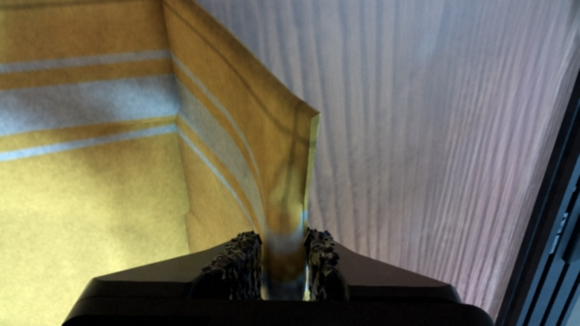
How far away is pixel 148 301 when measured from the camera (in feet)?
0.330

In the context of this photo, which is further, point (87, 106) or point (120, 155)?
point (120, 155)

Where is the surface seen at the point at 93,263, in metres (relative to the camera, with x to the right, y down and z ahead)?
(-0.093, 0.047, 0.290)

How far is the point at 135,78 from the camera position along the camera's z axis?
0.231 meters

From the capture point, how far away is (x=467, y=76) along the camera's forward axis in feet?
1.053

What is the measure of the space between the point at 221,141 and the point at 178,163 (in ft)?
0.181

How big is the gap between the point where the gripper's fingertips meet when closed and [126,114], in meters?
0.097

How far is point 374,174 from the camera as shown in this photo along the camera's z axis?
338 millimetres

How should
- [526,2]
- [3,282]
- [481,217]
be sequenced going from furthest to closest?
[481,217] → [526,2] → [3,282]

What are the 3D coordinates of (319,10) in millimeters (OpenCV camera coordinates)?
(13, -65, 262)

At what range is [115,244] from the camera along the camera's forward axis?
28.8 cm

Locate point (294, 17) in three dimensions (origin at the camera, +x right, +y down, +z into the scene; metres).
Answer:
(0.002, -0.061, 0.259)

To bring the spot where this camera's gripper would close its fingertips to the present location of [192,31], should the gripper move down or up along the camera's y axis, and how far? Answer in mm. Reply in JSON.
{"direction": "up", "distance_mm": 70}

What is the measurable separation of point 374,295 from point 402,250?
29.8cm

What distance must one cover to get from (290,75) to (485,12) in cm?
10.3

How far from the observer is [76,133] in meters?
0.241

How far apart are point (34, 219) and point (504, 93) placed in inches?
9.78

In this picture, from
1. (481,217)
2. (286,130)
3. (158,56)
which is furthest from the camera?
(481,217)

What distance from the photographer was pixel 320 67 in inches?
11.03

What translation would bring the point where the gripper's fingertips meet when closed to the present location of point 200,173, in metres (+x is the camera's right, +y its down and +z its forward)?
(-0.035, -0.023, 0.071)

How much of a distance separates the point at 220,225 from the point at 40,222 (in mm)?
77

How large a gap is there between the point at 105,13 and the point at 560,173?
11.93 inches

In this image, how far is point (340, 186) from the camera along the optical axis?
0.333 m

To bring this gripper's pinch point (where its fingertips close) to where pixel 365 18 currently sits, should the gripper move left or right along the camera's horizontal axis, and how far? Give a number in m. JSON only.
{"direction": "right", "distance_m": 0.036}

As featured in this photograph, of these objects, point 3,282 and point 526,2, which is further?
point 526,2

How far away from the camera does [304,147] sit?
0.159 metres
